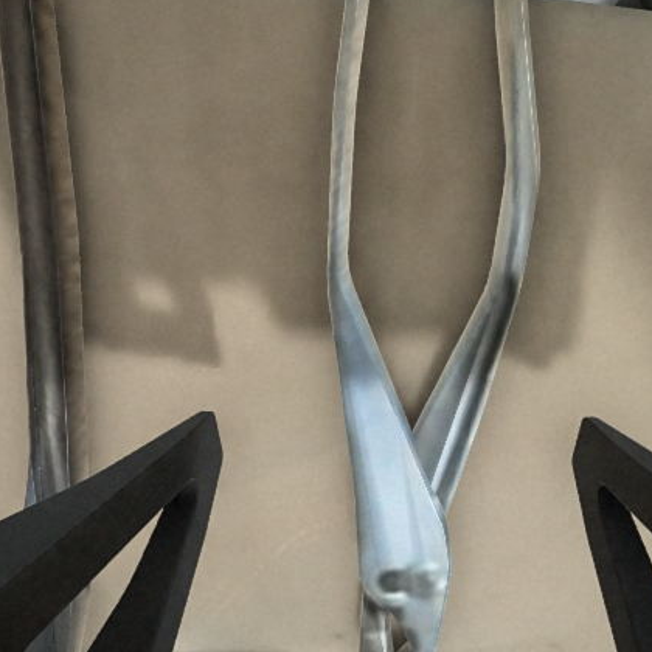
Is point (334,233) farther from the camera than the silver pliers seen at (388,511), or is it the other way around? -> the silver pliers seen at (388,511)
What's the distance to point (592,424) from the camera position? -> 3.9 inches
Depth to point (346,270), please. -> 4.6 inches
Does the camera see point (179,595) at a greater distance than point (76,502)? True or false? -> true
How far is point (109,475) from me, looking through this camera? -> 3.4 inches
